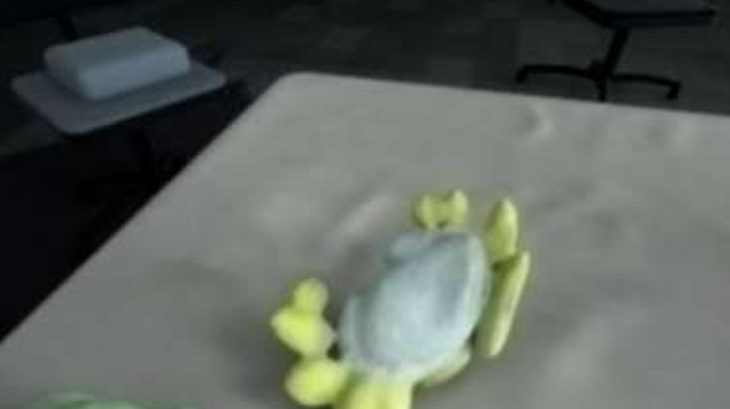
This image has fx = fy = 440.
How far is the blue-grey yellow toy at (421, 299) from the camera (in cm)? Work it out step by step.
True span: about 12.9 cm
Edges: (295, 399), (516, 225)
Apparent span = sqrt((516 - 295)^2 + (399 - 225)^2) = 281 px
Depth = focal length * true span / apparent span = 440 * 12.9 / 281 = 20.2 cm
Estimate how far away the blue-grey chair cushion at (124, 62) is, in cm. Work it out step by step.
True span: about 33.8 cm
Edges: (55, 78), (183, 49)
Apparent span = sqrt((183 - 55)^2 + (78 - 49)^2) = 131 px
Depth = focal length * true span / apparent span = 440 * 33.8 / 131 = 113.5 cm
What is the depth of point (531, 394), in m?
0.210
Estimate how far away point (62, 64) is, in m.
1.113
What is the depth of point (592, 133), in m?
0.404
